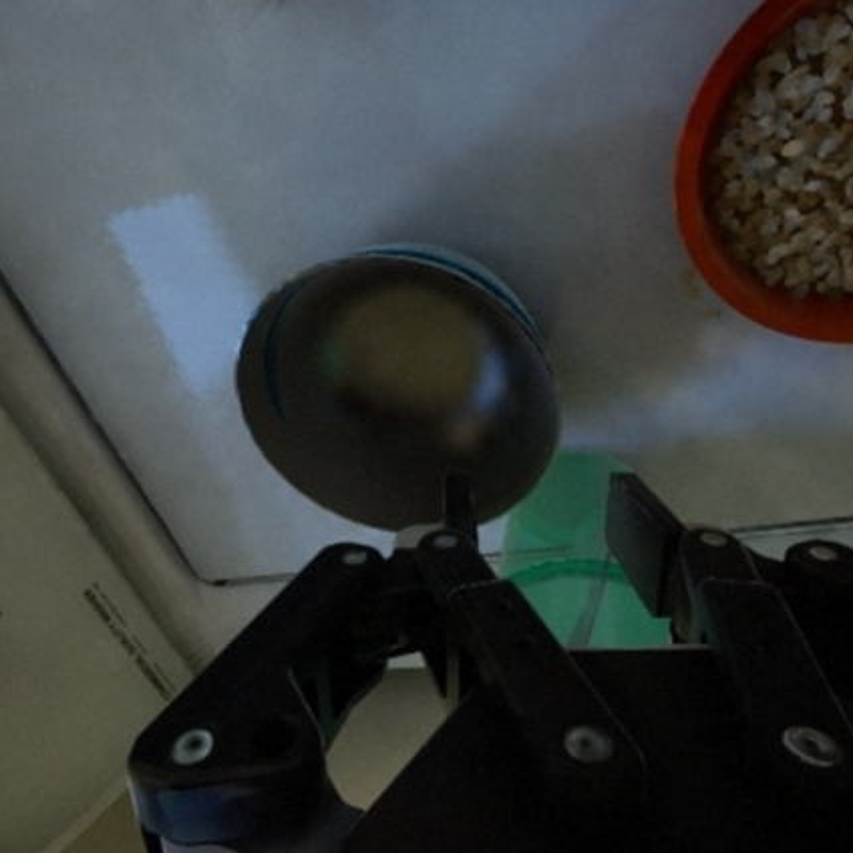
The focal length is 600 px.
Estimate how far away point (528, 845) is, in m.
0.063
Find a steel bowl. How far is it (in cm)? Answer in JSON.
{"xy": [417, 387], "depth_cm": 26.1}
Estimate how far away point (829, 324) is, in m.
0.194
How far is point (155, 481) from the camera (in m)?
0.345
